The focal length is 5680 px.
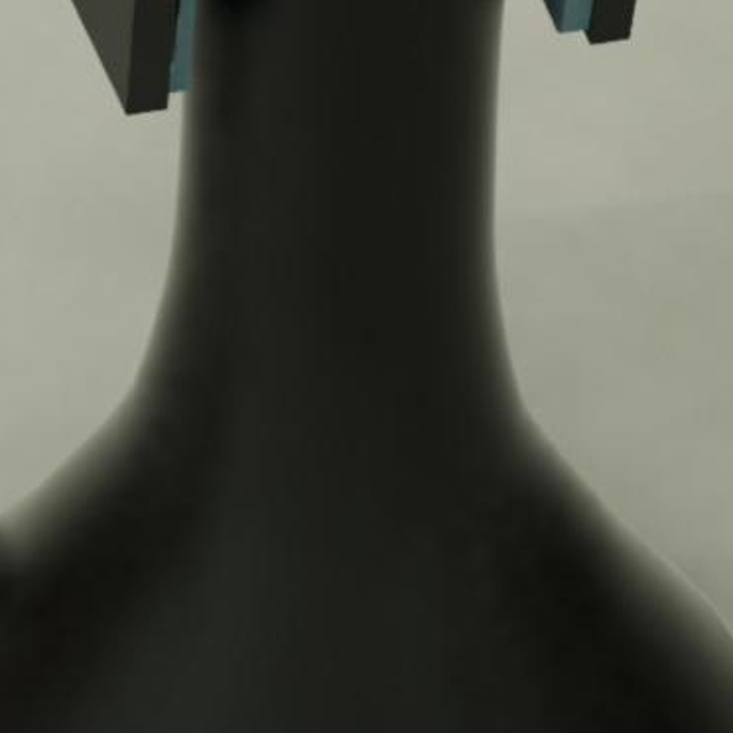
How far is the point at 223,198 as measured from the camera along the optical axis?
0.57 m

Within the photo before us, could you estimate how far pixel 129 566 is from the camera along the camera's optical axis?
0.60 meters

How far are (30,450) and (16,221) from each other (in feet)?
0.16

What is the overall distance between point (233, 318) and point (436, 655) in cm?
4.3

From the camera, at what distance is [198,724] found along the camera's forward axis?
0.59 metres

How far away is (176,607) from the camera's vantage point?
1.954ft

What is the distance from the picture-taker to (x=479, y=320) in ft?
1.93

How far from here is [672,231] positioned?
2.505 feet

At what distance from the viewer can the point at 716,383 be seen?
738 mm

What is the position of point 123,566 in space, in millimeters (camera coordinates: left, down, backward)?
(26, 21, -600)

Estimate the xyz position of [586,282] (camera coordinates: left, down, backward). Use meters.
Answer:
(-0.029, -0.011, -0.754)

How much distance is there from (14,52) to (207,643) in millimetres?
209

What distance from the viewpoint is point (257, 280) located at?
0.58m

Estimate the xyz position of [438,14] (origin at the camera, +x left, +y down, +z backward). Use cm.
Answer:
(-0.7, -3.5, -55.7)

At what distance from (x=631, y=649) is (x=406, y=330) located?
5.5 cm

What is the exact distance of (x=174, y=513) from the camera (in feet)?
1.95
